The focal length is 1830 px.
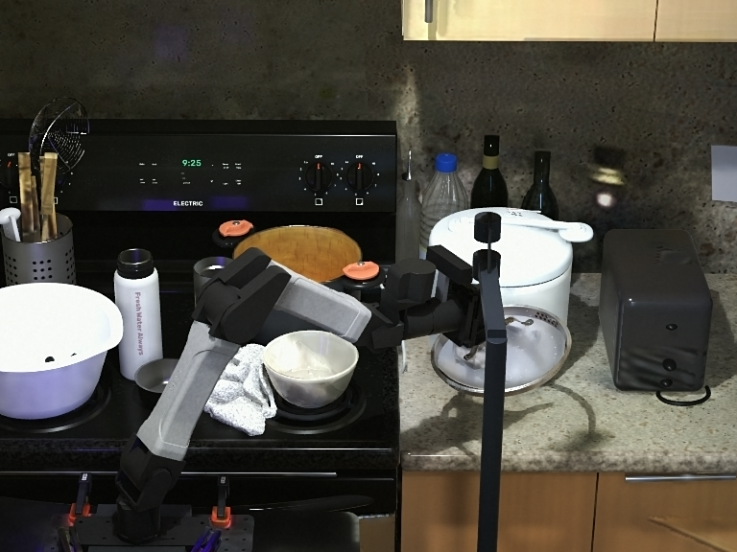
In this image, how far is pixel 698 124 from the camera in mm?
3384

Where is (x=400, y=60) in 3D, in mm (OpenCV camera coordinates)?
(58, -390, 3325)

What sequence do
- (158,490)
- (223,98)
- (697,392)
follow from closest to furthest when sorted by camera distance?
(158,490) < (697,392) < (223,98)

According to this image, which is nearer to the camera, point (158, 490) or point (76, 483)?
point (158, 490)

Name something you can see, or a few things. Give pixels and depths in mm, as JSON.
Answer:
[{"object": "wooden utensil", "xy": [27, 218], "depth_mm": 3191}, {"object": "dark glass bottle", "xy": [491, 193], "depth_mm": 3355}, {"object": "cream ceramic bowl", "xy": [297, 379], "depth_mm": 2916}]

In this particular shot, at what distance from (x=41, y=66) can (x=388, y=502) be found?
3.439 feet

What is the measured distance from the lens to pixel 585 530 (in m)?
3.110

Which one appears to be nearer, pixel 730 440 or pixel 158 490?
pixel 158 490

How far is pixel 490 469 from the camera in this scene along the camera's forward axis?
8.136 ft

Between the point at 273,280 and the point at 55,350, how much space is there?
0.661 m

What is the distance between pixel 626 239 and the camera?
10.637ft

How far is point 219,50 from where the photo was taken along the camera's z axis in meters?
3.315

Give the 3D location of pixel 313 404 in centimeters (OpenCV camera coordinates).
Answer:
(-8.9, 20.8, 296.3)

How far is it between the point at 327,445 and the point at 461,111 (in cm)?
77.5

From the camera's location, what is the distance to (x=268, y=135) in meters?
3.277

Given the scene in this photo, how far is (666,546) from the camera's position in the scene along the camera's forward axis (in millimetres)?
3126

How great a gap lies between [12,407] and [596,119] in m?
1.197

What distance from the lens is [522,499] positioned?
3.079m
